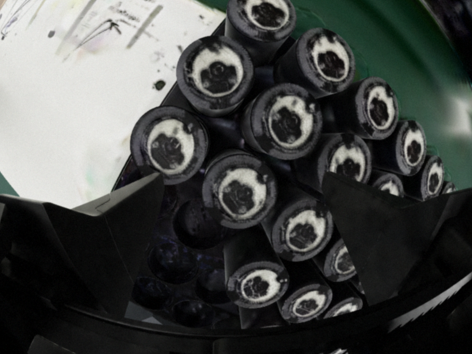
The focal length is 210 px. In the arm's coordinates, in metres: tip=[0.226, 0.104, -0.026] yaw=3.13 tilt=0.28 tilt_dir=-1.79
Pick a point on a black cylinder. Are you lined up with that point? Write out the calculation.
Black cylinder: pixel (183, 148)
Where the gripper would land: (235, 167)
Error right in the picture ≈ -0.039 m
Error up in the picture ≈ 0.015 m
Picture right, in the arm's axes = (cos(yaw), sin(yaw)) = (cos(3.13), sin(3.13)) = (-1.000, 0.012)
Picture up, in the arm's axes = (-sin(yaw), cos(yaw)) = (-0.012, -1.000)
Move = error right * picture right + error up * picture up = -0.039 * (-1.000, 0.012) + 0.015 * (-0.012, -1.000) = (0.039, -0.015) m
New position = tip + move = (0.226, 0.104) + (0.039, -0.015) = (0.265, 0.089) m
Length of the move = sqrt(0.039^2 + (-0.015)^2) = 0.042 m
Lined up (within 0.02 m)? 0.042 >= 0.02, so no
